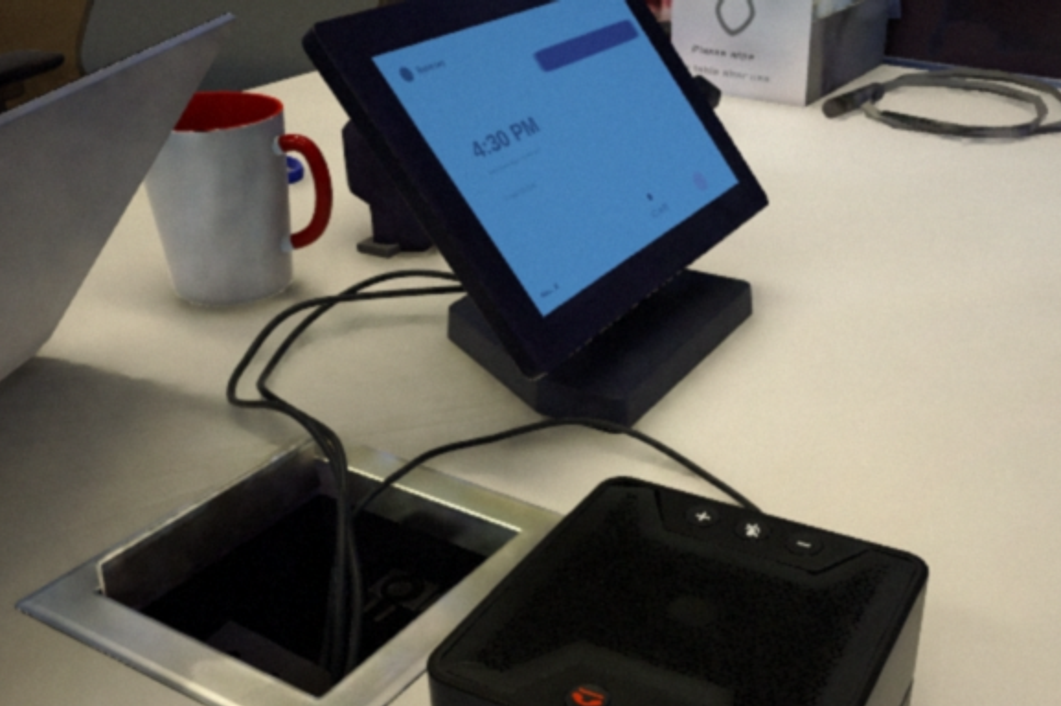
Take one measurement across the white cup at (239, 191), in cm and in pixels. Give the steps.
Real size ≈ 13.0 cm
Opposite edges: (211, 92), (270, 296)
Size in the image = √((270 - 211)² + (296 - 92)²) = 212 px
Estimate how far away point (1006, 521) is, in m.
0.53
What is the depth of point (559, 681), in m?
0.33
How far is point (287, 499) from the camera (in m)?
0.55
